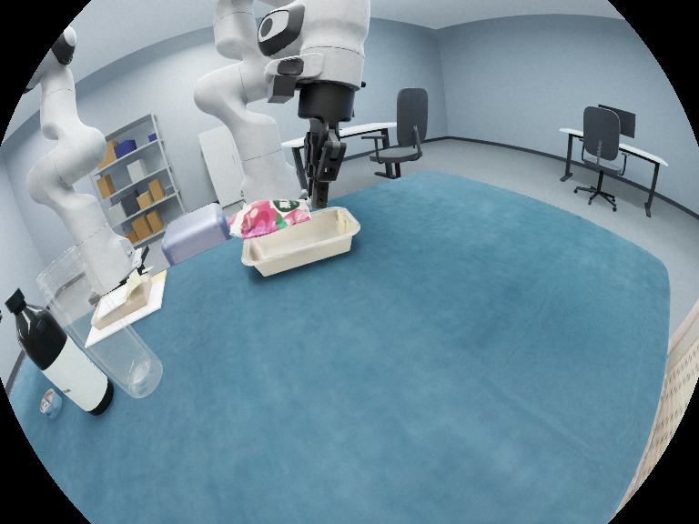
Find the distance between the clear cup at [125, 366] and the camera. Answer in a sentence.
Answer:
The image puts the clear cup at [125, 366] at a depth of 18.1 cm.
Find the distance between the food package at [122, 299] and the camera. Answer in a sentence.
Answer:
The image puts the food package at [122, 299] at a depth of 32.4 cm.
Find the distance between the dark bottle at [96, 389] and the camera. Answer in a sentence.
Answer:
The image puts the dark bottle at [96, 389] at a depth of 17.2 cm.
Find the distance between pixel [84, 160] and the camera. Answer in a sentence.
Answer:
The image puts pixel [84, 160] at a depth of 30.1 cm.
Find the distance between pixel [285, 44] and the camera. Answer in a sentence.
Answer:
The image puts pixel [285, 44] at a depth of 24.8 cm.
